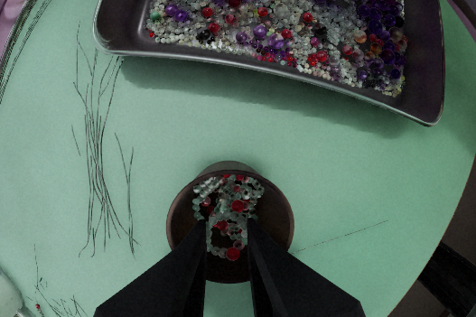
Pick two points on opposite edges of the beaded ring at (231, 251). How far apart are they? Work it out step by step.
Physical span ~ 2.4 cm
Edges: (226, 211), (226, 257)
Apparent span = 257 - 211 = 46 px
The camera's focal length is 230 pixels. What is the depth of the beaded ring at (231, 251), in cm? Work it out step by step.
Depth = focal length * physical span / apparent span = 230 * 2.4 / 46 = 12.0 cm
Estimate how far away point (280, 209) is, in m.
0.123
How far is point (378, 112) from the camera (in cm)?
15.7
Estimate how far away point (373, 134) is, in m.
0.162
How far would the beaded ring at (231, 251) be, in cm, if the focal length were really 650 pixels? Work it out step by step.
Depth = focal length * physical span / apparent span = 650 * 2.4 / 46 = 33.9 cm
